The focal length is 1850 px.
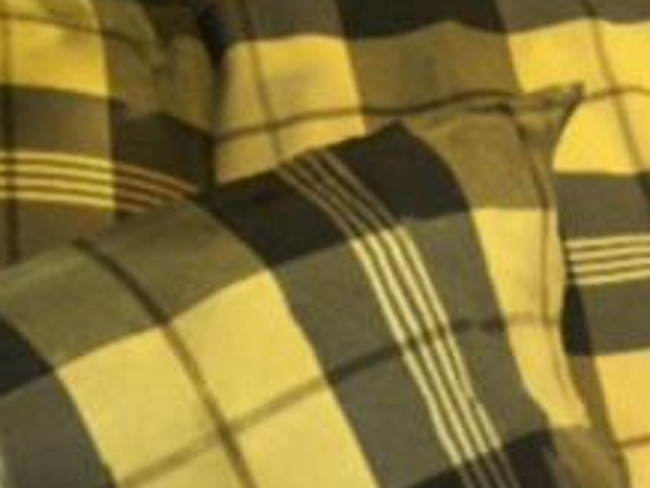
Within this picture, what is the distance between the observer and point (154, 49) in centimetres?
146.4

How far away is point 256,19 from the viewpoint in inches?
58.40

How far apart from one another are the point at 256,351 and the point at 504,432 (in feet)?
0.540

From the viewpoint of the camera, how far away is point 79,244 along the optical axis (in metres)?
1.115

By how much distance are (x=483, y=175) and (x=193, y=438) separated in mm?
284

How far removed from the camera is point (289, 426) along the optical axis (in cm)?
104.3

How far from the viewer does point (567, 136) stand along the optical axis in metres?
1.475

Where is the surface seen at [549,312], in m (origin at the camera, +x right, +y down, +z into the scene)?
(0.150, 0.046, 1.227)

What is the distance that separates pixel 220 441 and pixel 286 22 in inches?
20.98

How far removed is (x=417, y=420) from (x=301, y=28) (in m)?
0.486

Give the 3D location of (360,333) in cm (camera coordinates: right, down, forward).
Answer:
(2.1, 5.3, 108.1)

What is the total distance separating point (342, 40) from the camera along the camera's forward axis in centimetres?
148.1

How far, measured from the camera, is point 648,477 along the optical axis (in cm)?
131.6

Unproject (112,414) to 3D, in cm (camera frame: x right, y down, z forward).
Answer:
(-11.6, 9.3, 101.8)

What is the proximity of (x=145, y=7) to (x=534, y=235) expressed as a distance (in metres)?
0.463

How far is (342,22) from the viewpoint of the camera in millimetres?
1490

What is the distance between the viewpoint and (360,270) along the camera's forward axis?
3.614 feet
